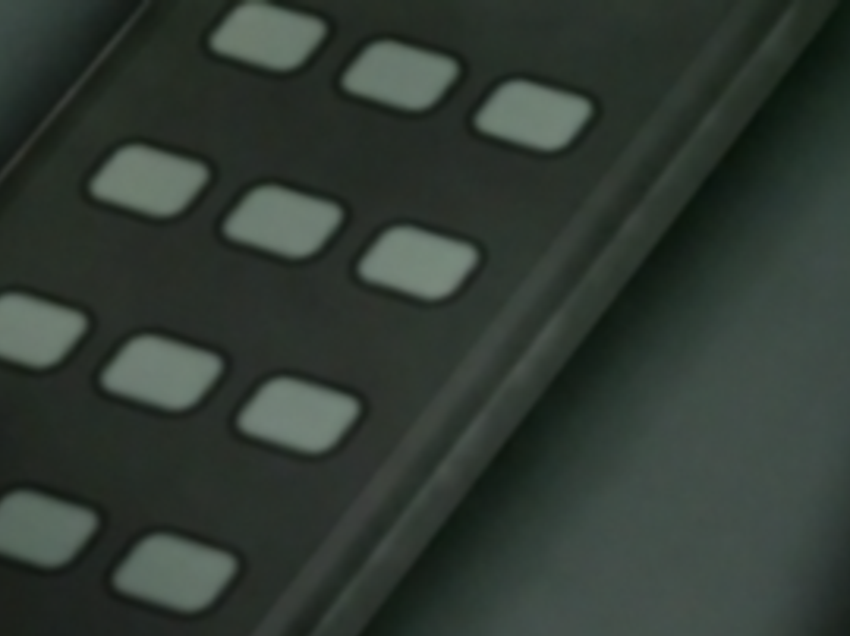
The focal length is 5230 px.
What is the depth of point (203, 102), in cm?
39.8
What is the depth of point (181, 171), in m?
0.396
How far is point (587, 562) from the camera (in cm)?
40.9
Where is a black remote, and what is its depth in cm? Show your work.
Position in the image: (221, 288)
Edge pixels: (0, 173), (450, 515)
Span in the image = sqrt((450 - 0)^2 + (515 - 173)^2) = 565 px
Actual span: about 4.3 cm
Depth = focal length * actual span / span in the image = 5230 * 4.3 / 565 = 39.8 cm
